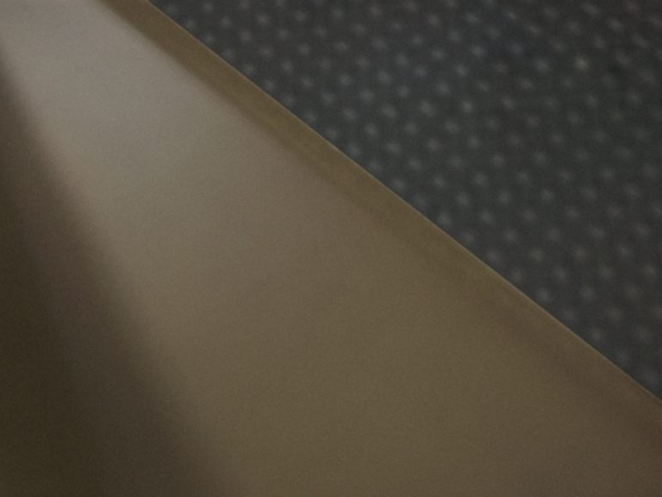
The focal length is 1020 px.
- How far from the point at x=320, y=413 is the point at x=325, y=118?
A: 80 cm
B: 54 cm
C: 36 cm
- A: 80 cm
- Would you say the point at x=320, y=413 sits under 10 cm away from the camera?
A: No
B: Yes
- A: No
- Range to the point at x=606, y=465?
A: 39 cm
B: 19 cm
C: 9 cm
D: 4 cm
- B: 19 cm
